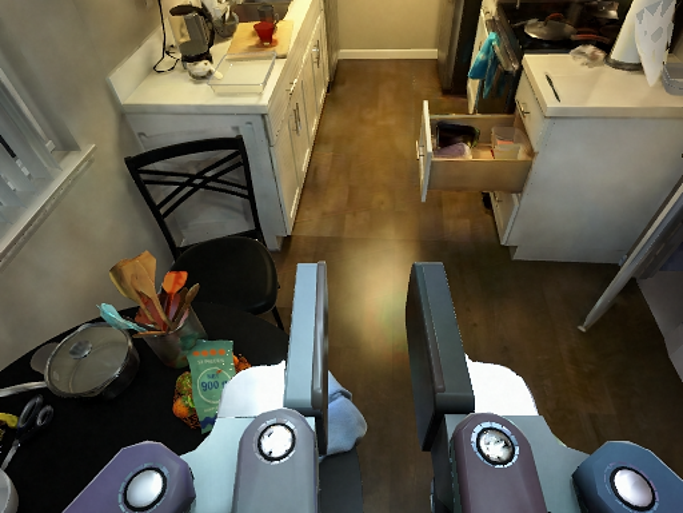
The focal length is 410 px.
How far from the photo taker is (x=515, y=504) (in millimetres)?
57

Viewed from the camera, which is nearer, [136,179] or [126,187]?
[136,179]

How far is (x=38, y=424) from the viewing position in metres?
0.98

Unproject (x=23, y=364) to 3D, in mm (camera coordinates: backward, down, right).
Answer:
(-1102, 290, -860)

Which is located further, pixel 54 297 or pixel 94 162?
pixel 94 162

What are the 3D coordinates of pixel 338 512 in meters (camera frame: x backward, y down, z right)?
(-0.839, 0.526, -0.007)

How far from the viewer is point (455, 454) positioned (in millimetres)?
63

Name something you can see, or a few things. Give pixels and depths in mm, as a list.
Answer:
- utensil holder (159,329): 1027 mm
- black scissors (22,433): 965 mm
- chair (228,271): 1640 mm
- clear glass saucepan lid (76,376): 959 mm

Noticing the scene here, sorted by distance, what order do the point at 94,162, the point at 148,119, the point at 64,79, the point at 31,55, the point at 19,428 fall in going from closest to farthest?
1. the point at 19,428
2. the point at 31,55
3. the point at 64,79
4. the point at 94,162
5. the point at 148,119

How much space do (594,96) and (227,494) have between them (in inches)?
76.11

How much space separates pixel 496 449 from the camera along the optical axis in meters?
0.06

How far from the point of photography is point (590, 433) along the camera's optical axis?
160.5 cm

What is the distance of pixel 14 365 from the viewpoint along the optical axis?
1.10 meters

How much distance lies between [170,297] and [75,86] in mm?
1011

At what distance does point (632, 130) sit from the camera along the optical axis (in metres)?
1.60

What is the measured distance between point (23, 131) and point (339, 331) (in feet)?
4.71

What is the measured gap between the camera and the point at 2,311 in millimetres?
1233

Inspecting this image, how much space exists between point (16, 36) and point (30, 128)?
269mm
